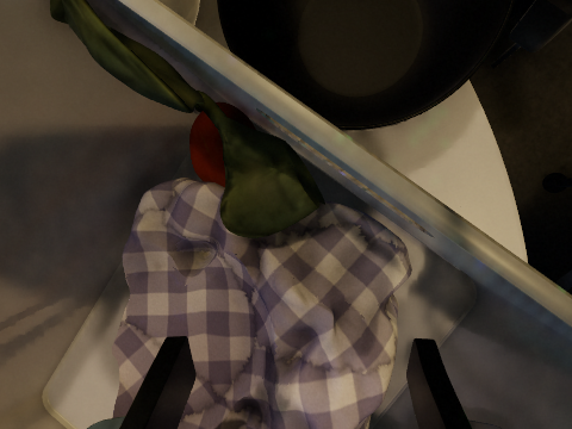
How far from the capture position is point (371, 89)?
0.795 feet

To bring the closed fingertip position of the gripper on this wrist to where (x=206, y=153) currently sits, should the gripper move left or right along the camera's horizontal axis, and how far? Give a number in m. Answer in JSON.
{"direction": "left", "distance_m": 0.055}

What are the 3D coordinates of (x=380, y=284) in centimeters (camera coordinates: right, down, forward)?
(6.0, 4.4, 19.9)

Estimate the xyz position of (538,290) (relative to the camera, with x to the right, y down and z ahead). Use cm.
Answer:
(7.2, 2.1, 8.6)

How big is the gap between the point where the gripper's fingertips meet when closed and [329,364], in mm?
71

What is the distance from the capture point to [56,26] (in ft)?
0.491

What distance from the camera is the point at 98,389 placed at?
31.9 cm

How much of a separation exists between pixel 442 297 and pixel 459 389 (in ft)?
0.217

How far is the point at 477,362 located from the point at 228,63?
21.7 cm

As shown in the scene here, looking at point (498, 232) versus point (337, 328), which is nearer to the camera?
point (337, 328)

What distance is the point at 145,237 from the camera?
0.231m

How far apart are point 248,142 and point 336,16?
0.143 meters

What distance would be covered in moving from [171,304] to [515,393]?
0.702 ft

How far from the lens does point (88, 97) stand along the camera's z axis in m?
0.181

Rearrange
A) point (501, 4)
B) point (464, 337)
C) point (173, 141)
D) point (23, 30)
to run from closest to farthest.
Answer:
point (23, 30)
point (501, 4)
point (464, 337)
point (173, 141)

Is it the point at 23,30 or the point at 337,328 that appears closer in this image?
the point at 23,30

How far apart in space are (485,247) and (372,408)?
0.433 feet

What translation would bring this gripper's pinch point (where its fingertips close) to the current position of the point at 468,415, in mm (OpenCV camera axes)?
(98, 69, 53)

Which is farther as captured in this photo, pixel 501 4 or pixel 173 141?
pixel 173 141

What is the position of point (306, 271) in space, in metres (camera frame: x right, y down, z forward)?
(0.013, 0.034, 0.196)

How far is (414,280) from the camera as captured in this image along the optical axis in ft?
0.805

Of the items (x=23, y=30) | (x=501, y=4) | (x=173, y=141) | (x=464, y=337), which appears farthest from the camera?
(x=173, y=141)

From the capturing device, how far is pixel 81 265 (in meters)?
0.260

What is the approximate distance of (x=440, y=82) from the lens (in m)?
0.210

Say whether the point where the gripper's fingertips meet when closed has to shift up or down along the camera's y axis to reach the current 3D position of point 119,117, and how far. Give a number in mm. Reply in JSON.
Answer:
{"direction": "up", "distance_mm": 104}

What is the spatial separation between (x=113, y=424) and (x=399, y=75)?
0.834 feet

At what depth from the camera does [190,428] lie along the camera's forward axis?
218 millimetres
